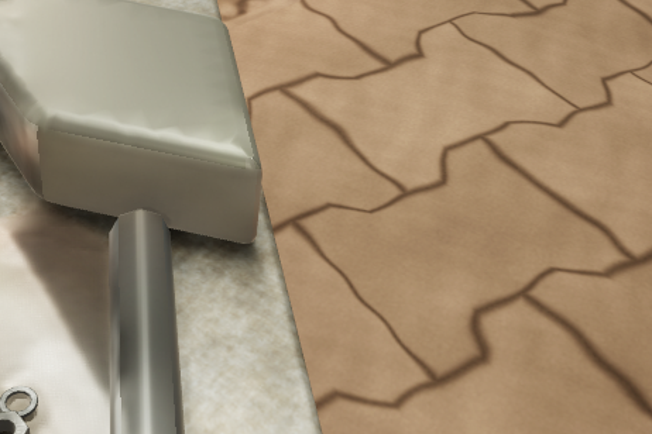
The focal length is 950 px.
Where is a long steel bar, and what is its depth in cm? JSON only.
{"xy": [130, 279], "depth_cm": 31.4}
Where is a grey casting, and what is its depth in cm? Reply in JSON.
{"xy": [43, 65], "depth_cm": 36.3}
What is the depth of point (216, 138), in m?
0.338
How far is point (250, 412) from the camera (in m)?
0.303
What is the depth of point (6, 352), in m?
0.312
